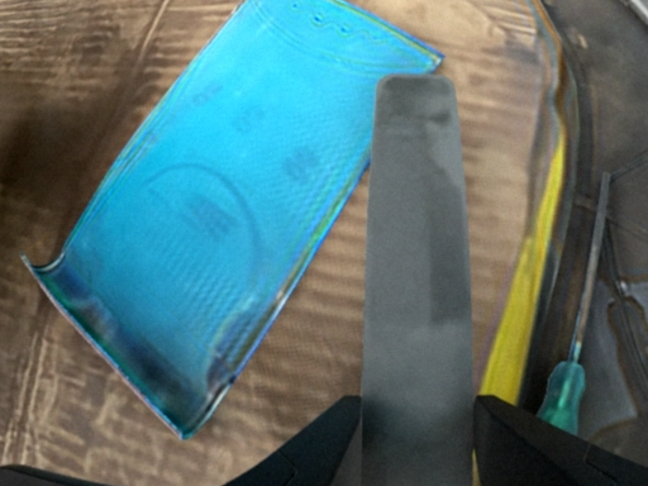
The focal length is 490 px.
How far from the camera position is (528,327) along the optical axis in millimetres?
148

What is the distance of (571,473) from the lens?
0.187 ft

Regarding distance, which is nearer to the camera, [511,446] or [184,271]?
[511,446]

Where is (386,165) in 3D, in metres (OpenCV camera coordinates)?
(0.016, -0.020, 0.125)

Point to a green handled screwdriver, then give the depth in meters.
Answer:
(560, 406), 0.142 meters

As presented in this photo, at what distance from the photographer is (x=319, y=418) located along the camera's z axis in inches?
3.41

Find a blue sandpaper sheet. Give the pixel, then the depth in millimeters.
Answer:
(155, 292), 167 millimeters

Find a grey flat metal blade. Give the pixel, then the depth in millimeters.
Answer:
(405, 395), 105 millimeters

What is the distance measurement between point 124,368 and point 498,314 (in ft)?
0.41

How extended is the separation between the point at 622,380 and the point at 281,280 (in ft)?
0.43

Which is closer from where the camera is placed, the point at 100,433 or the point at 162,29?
the point at 100,433

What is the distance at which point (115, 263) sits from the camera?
0.17 meters

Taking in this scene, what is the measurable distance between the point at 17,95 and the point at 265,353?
0.608 feet

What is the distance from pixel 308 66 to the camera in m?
0.17

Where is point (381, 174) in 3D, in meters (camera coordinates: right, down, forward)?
(0.015, -0.018, 0.124)

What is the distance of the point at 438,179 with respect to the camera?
12.2 cm

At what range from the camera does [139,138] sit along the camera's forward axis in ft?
0.60

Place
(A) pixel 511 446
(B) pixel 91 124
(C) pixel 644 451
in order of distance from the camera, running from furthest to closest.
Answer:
(B) pixel 91 124
(C) pixel 644 451
(A) pixel 511 446

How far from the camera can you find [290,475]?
62mm

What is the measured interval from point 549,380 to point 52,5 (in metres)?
0.31
